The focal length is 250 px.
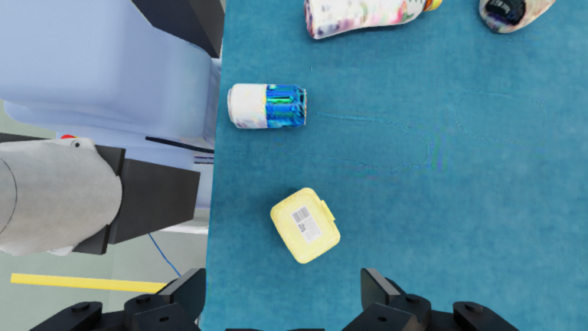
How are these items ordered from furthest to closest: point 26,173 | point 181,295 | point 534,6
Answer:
point 534,6
point 26,173
point 181,295

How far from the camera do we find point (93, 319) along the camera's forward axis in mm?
83

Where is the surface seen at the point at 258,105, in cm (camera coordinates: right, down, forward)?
(-5.1, -8.6, 35.4)

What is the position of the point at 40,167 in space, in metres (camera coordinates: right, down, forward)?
(-0.305, 0.002, 0.296)

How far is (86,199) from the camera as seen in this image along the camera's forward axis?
0.343 m

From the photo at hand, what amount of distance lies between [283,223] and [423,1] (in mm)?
404

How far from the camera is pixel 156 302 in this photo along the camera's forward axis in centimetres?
9.1

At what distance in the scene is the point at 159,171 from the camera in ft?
1.658

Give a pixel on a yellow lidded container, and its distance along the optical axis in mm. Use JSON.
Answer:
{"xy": [317, 230], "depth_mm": 333}

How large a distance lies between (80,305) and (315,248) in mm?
274

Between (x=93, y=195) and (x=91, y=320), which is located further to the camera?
(x=93, y=195)

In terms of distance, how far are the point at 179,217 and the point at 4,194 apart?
0.394 meters

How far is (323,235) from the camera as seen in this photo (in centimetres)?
33.3

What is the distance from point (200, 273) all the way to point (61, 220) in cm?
31.3

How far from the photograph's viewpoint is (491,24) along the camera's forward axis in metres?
0.430

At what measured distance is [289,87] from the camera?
36.3cm

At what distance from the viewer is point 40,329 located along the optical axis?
0.241 ft

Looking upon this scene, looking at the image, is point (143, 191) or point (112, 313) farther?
point (143, 191)
